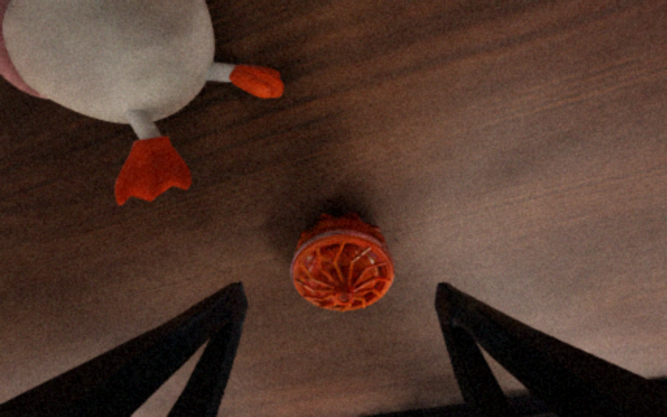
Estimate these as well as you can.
The lateral correction needed for point column 431, row 1 is to the right.
In the left-right direction, the orange round slotted toy at column 353, row 249 is displaced from the claw by 0.006 m to the right.
Depth aside, aligning with point column 452, row 207 needs a move of 0.061 m to the right and 0.027 m up.
The in-plane displacement between the gripper axis and point column 253, row 360 amounts to 0.074 m to the left and 0.127 m down.
Relative to the camera, the orange round slotted toy at column 353, row 249 sits at a depth of 0.098 m.
To aim directly at the orange round slotted toy at column 353, row 249, the end effector must shift, in its own camera frame, up.
